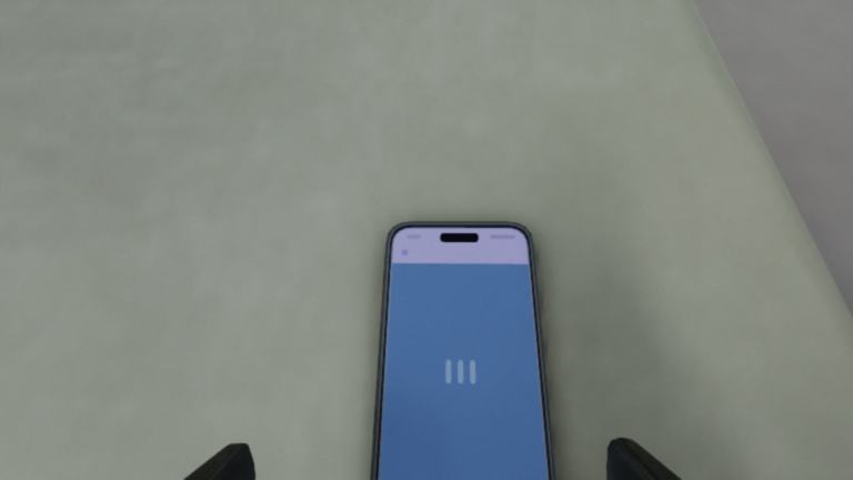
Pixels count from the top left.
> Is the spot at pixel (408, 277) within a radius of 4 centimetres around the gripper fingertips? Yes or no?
no
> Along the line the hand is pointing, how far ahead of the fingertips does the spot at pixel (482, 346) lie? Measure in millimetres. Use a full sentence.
The gripper's remaining advance to be level with the spot at pixel (482, 346) is 68 millimetres.
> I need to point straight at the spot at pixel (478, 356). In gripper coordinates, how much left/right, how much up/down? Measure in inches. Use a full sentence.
The in-plane displacement from the gripper axis to the spot at pixel (478, 356) amounts to 0.9 inches to the right and 0.8 inches down.
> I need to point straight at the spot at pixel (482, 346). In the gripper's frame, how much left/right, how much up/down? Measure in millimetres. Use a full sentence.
The sideways and vertical offset from the gripper's axis to the spot at pixel (482, 346) is 25 millimetres to the right and 18 millimetres down.
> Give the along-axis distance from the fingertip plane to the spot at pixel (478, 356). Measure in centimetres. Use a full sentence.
To be level with the spot at pixel (478, 356), the gripper must still advance 6.5 centimetres.
